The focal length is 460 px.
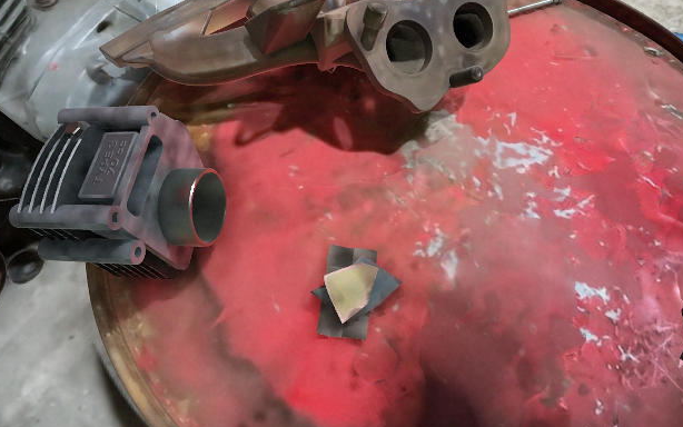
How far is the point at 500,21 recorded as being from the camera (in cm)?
35.9

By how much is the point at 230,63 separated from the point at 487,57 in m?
0.201

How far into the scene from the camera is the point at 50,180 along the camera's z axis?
275 mm

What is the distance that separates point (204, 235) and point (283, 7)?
0.169 m

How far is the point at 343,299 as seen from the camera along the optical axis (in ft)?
1.030

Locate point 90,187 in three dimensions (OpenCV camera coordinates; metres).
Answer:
(-0.153, -0.016, 0.281)

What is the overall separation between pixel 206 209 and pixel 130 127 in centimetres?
8.3

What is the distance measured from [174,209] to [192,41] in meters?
0.148

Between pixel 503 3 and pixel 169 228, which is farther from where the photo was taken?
pixel 503 3

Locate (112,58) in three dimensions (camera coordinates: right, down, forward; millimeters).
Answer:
(-181, -123, 363)

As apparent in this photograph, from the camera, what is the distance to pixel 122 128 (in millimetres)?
306

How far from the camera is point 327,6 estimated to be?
1.364ft

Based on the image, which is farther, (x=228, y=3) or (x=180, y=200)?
(x=228, y=3)

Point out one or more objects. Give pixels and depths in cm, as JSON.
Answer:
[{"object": "thin silver metal rod", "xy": [553, 0], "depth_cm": 48.7}, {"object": "rusty exhaust manifold", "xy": [445, 20], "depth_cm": 33.9}, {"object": "pale yellow-green scrap", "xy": [354, 282], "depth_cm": 32.0}, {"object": "grey cylinder block", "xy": [111, 216], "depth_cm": 26.5}]

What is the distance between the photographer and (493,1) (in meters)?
0.355

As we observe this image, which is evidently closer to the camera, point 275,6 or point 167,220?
point 275,6

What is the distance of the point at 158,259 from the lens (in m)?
0.331

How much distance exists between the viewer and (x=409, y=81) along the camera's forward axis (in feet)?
1.083
